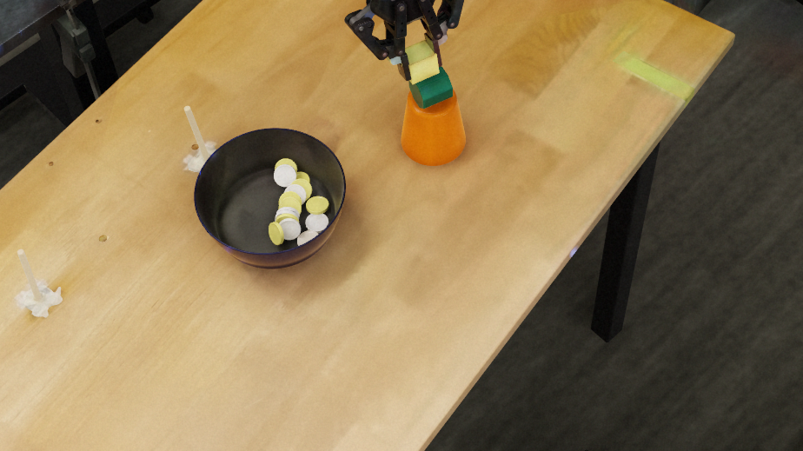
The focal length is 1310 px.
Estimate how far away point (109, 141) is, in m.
1.592
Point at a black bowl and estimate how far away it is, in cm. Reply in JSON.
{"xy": [252, 199], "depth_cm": 152.1}
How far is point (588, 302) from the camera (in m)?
2.259
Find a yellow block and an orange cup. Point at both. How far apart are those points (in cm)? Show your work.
Yellow block: at (427, 65), depth ~ 142.0 cm
Orange cup: at (426, 128), depth ~ 149.3 cm
Offset across the image ~ 6.9 cm
Depth offset = 149.3 - 142.0 = 7.3 cm
Straight-line distance = sqrt(offset across the image**2 + depth offset**2) = sqrt(6.9**2 + 7.3**2) = 10.0 cm
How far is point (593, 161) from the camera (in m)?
1.528
